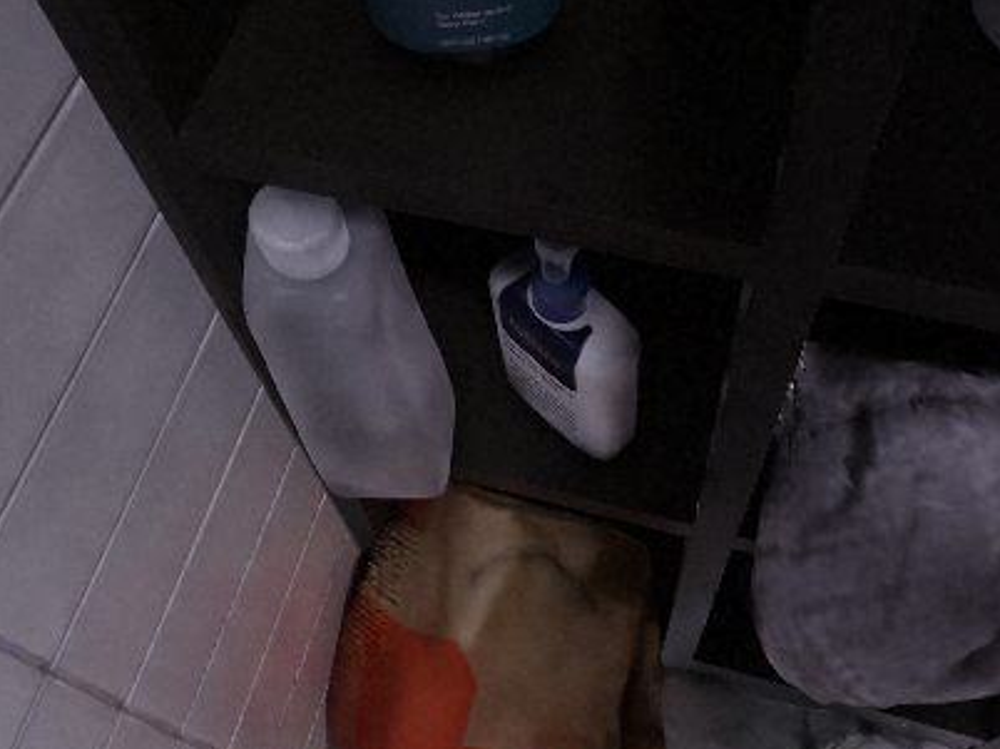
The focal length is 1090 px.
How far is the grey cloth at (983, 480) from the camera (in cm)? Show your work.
Actual size ≈ 15.8 cm
Edge pixels: (974, 699), (990, 341)
Apparent size = sqrt((990 - 974)^2 + (699 - 341)^2) = 358 px
Depth = focal length * actual size / apparent size = 1090 * 15.8 / 358 = 48.1 cm
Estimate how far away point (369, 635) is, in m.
0.66
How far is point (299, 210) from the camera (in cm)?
37.2
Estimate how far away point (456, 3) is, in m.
0.33
